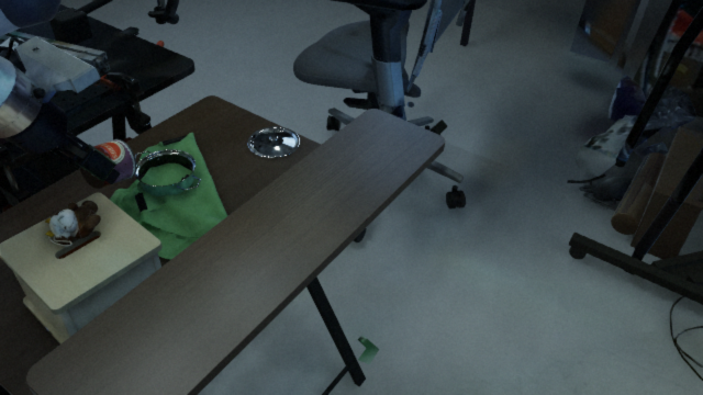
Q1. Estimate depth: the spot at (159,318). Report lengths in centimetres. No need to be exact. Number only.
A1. 63

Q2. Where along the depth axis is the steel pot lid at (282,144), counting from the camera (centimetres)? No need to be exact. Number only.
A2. 108

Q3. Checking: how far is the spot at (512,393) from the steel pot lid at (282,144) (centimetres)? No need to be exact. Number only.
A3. 90

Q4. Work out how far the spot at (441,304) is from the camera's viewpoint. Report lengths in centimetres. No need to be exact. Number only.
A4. 169

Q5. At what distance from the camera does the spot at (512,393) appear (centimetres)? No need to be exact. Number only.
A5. 148

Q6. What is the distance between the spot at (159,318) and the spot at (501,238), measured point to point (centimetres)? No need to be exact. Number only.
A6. 145

